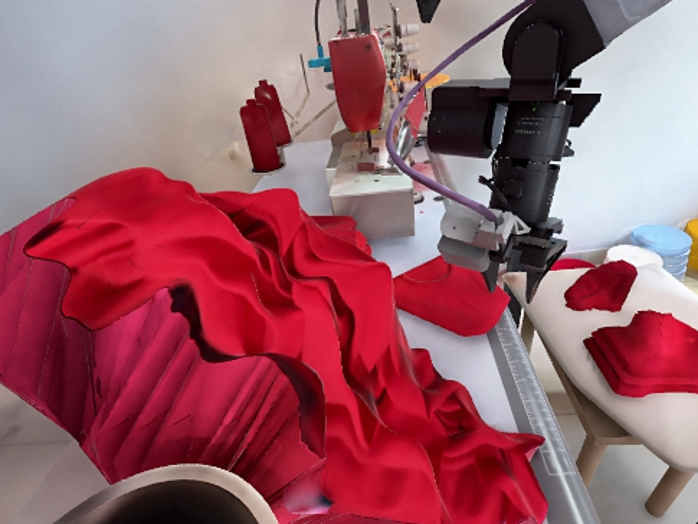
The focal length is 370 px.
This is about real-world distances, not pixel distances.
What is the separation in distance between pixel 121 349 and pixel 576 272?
100.3 centimetres

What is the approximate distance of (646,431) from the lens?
587mm

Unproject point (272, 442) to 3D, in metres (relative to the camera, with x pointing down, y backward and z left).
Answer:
(0.097, -0.201, 0.040)

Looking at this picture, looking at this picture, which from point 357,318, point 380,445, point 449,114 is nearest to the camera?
point 380,445

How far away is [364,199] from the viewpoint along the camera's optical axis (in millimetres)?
603

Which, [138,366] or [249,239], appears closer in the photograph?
[138,366]

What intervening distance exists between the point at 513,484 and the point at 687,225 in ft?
5.915

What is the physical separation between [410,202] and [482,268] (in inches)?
12.29

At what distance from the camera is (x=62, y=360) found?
0.728ft

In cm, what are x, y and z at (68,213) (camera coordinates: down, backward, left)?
(-3.0, -23.8, 17.3)

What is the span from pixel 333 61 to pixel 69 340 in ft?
1.606

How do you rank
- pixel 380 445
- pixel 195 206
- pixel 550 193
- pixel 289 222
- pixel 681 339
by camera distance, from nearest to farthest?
pixel 380 445
pixel 195 206
pixel 289 222
pixel 550 193
pixel 681 339

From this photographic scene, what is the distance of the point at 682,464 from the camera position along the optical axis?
0.543 m

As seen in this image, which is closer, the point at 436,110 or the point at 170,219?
the point at 170,219

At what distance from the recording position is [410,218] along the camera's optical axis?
615mm

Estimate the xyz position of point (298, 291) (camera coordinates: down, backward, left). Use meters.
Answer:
(0.021, -0.272, 0.036)

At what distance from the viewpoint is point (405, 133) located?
27.98 inches

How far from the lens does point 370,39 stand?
0.526m

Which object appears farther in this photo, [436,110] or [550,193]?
[436,110]

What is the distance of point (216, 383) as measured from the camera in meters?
0.205

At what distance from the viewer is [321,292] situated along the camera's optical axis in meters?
0.270

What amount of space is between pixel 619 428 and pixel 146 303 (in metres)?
0.841

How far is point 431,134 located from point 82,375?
1.126 feet
